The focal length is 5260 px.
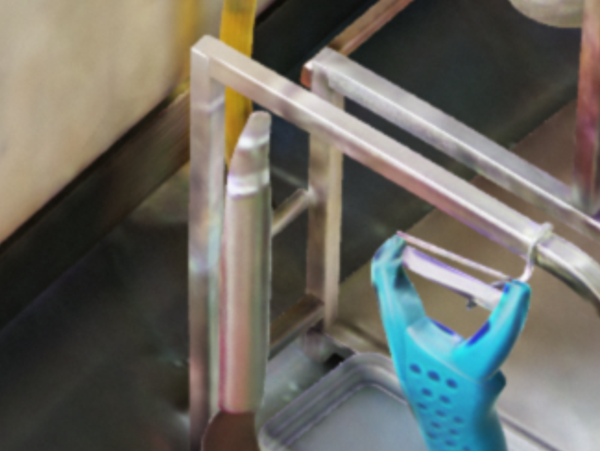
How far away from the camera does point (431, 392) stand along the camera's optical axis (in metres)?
1.88

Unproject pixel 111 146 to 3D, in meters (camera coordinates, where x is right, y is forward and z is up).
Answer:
(-0.077, 2.161, 0.032)

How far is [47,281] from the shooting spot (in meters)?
2.16

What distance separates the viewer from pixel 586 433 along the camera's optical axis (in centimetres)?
208.0

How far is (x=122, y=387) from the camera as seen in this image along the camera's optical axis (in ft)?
6.96

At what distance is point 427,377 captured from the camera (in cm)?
188.1

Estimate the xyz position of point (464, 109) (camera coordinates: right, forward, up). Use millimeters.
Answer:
(70, 2239, 49)

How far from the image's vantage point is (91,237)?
85.52 inches

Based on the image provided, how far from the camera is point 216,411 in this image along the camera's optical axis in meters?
2.08

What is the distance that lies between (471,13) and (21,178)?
0.26 metres

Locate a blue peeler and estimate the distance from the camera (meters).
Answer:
[464, 392], 1.874 meters

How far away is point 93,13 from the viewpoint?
2097 mm
